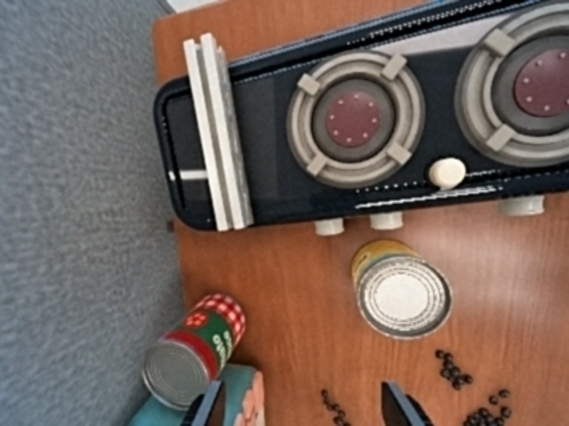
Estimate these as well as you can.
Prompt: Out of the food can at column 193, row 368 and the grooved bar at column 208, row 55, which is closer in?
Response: grooved bar

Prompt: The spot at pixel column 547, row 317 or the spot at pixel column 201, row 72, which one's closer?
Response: spot at pixel column 201, row 72

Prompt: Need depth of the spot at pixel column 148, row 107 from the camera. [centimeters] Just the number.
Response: 23

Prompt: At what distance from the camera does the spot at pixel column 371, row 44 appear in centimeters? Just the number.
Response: 14

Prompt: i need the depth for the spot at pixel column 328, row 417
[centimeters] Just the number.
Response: 25

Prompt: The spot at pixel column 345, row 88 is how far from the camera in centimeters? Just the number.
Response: 14

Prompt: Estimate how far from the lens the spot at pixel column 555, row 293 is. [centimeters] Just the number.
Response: 19

